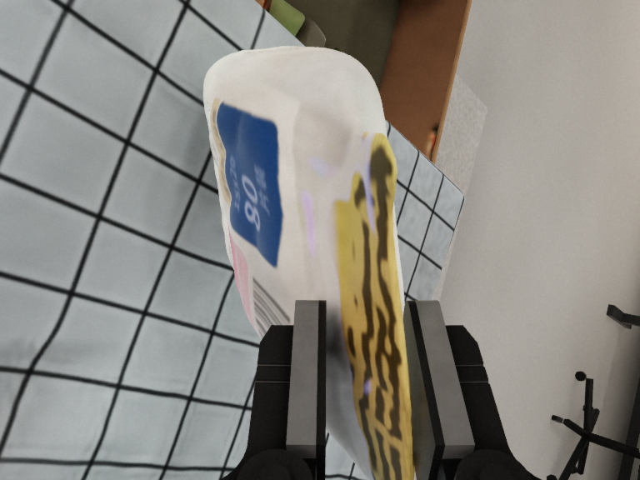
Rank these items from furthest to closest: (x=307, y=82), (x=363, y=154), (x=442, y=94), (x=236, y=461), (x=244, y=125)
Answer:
1. (x=442, y=94)
2. (x=236, y=461)
3. (x=244, y=125)
4. (x=307, y=82)
5. (x=363, y=154)

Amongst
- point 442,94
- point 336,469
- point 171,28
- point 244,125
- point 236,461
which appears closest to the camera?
point 244,125

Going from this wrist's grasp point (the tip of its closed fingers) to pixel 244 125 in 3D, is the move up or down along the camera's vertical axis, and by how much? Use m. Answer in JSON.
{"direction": "up", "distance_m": 0.055}

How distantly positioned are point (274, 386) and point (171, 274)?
0.21 meters

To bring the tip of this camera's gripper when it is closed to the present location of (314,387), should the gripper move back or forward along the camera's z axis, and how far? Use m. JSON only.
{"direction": "back", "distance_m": 0.021}

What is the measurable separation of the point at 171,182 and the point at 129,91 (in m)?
0.05

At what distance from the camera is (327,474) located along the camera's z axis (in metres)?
0.44

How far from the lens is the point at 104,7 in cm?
26.0

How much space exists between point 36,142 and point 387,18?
2.787 feet

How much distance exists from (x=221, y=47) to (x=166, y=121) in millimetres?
53

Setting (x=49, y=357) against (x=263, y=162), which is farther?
(x=49, y=357)

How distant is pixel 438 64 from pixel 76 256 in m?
0.79

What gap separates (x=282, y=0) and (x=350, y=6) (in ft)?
0.61

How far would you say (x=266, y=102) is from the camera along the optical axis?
14.3cm

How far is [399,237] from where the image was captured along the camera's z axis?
1.550 feet

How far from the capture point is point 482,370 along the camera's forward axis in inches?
4.52

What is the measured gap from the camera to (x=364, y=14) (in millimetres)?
942

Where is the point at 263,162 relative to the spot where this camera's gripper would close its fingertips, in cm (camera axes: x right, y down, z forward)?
(-2.4, -4.4, 1.8)

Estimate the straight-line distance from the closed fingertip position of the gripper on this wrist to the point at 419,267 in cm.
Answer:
38.3

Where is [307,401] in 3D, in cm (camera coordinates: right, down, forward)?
(-0.2, 2.9, 10.4)

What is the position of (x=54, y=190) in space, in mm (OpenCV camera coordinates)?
(-116, -22, 255)

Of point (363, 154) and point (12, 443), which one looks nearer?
point (363, 154)

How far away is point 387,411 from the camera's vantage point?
0.394 ft

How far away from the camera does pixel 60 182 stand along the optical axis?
256 millimetres

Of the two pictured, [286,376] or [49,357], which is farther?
[49,357]

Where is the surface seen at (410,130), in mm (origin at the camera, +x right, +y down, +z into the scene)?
(146, -177, 947)

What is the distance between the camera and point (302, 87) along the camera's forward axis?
132 millimetres
